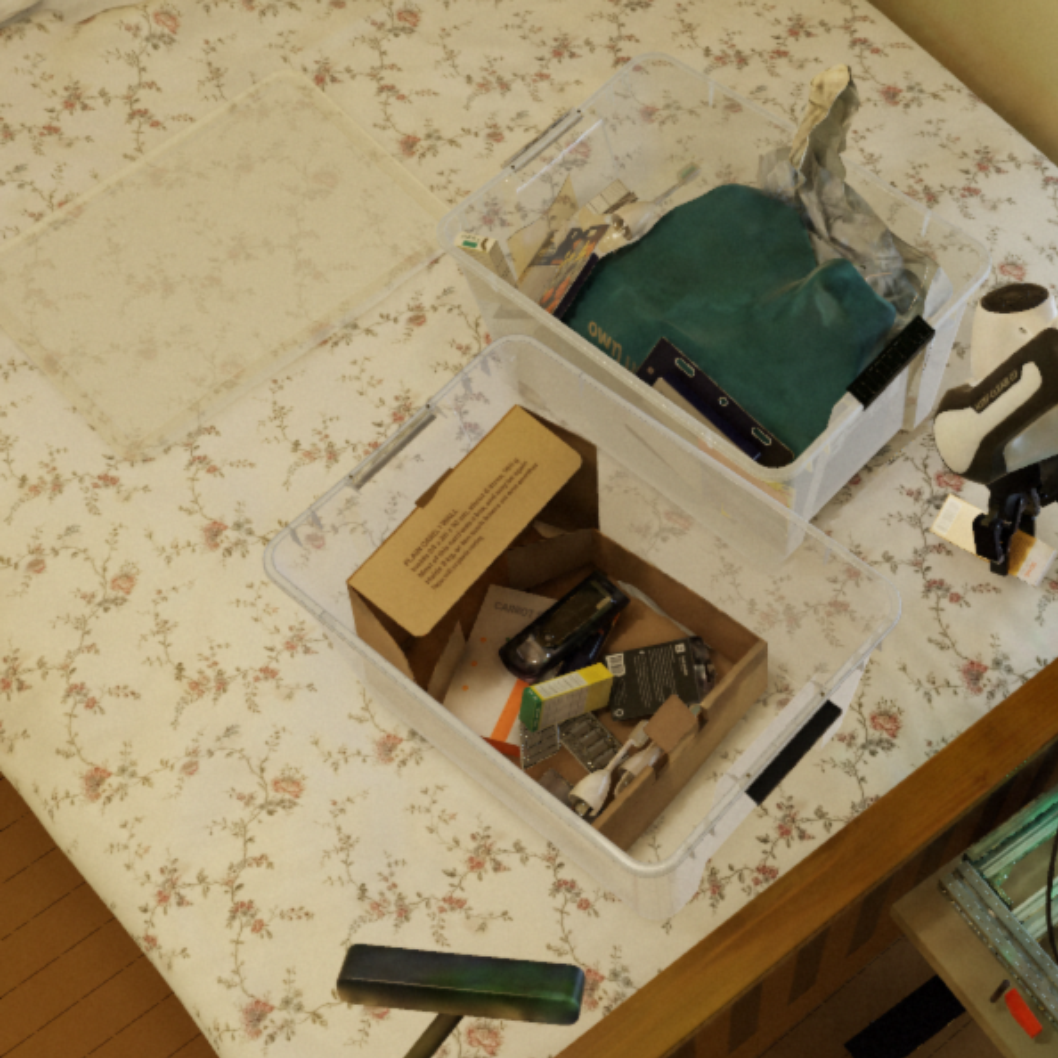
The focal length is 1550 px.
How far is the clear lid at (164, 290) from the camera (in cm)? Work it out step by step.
Physical size: about 54.2 cm
Endpoints: (44, 373), (379, 144)
Size in the image = sqrt((379 - 44)^2 + (373 - 144)^2) = 406 px
Depth = focal length * physical size / size in the image = 1550 * 54.2 / 406 = 206.9 cm
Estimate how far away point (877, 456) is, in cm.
192.4
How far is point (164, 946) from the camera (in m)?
1.645
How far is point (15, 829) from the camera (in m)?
2.578
